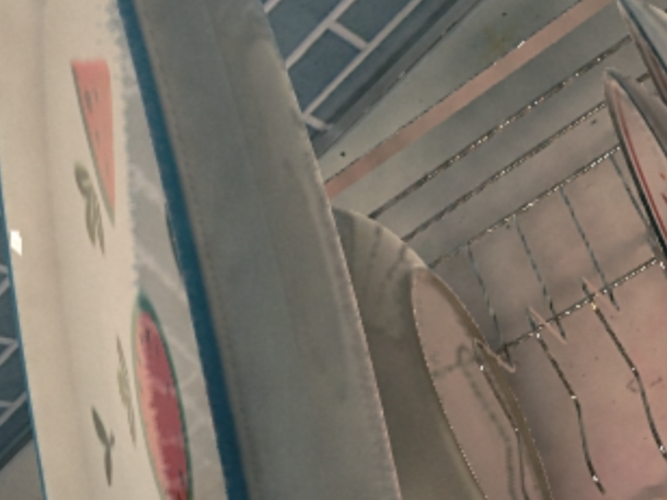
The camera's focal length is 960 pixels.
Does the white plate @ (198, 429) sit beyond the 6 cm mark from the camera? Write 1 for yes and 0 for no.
1

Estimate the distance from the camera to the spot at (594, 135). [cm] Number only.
49.4

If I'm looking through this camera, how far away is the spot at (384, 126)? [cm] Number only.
59.4

